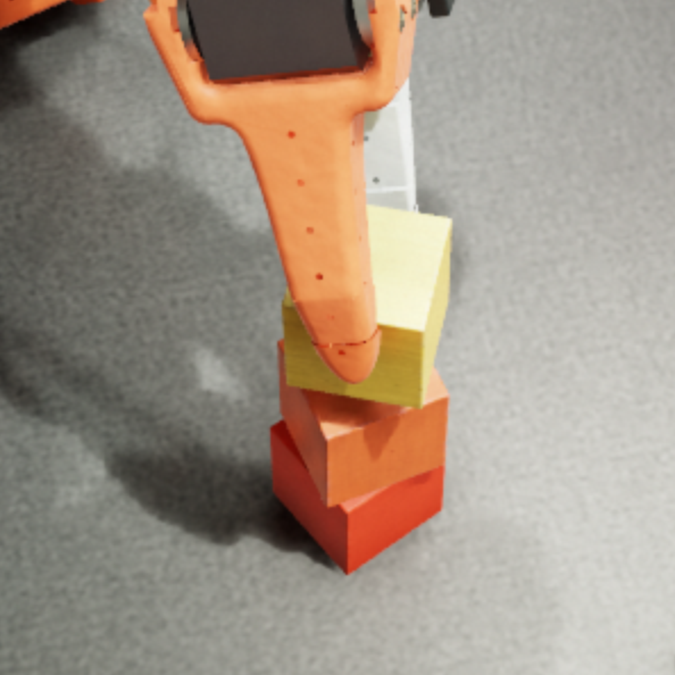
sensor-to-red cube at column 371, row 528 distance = 50.6 cm
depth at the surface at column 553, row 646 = 50.6 cm
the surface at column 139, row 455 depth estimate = 53.6 cm
